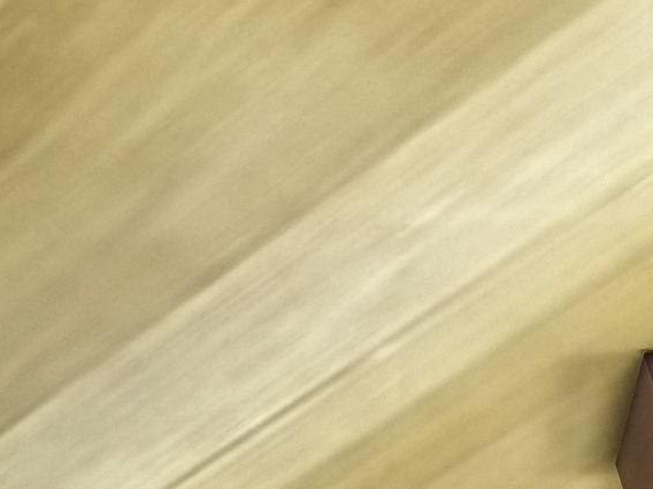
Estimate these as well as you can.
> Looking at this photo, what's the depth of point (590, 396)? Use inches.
10.2
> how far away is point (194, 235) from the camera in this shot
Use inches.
9.2
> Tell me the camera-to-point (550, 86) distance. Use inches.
8.8
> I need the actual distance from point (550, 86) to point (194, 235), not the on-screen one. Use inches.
2.3
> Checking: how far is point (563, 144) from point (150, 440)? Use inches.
3.3
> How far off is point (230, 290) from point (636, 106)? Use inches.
2.7
